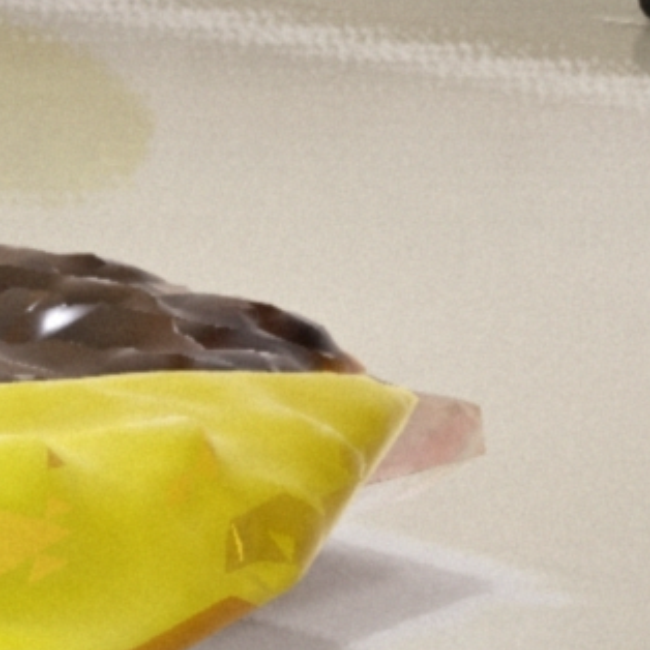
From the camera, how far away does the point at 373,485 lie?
0.43 m

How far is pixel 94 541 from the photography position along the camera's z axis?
261 millimetres

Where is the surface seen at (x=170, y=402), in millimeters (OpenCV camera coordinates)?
(-13, 7, 294)

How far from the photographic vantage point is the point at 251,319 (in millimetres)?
390

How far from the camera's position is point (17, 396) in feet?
0.98

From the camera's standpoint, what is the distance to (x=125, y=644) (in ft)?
0.82

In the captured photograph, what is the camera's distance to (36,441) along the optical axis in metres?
0.27

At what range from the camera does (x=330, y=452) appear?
11.54 inches

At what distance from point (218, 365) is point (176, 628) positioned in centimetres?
11.0

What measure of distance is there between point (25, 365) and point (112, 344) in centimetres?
1.9

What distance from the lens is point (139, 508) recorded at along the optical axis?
10.52 inches

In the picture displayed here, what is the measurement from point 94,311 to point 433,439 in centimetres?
8.2

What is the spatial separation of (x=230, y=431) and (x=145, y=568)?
0.03 m

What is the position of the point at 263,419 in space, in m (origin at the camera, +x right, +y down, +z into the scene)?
(-0.005, 0.008, 0.295)

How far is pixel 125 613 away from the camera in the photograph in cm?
25.5

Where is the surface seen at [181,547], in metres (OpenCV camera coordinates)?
(-0.011, 0.018, 0.266)
